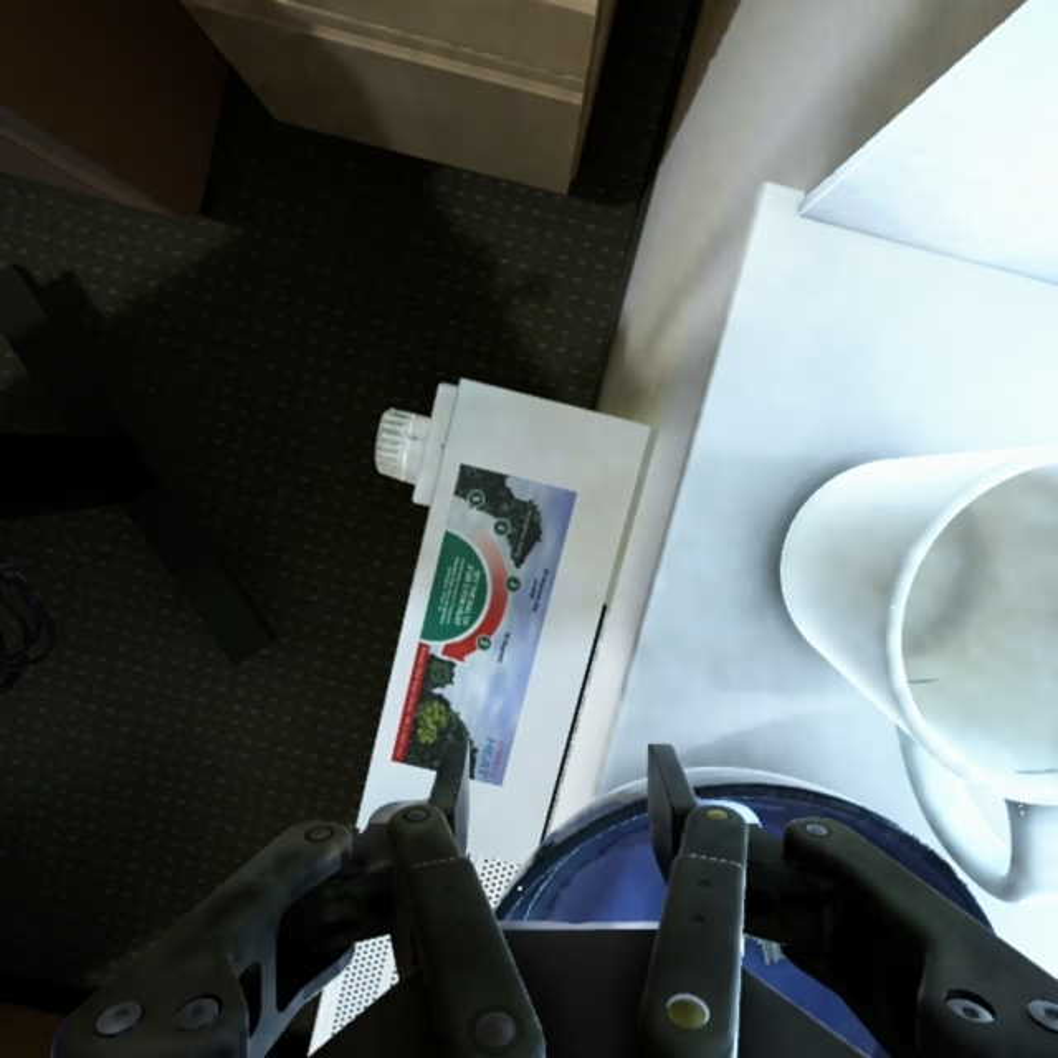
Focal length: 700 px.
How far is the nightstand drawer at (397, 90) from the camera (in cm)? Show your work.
Real span ≈ 38.5 cm
Edge pixels: (216, 46), (576, 134)
Apparent span = √((576 - 216)² + (134 - 46)²) = 371 px
Distance = focal length × real span / apparent span = 700 × 38.5 / 371 = 72.6 cm
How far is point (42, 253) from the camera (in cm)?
101.5
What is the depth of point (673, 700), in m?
0.283
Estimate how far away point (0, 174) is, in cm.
100.4
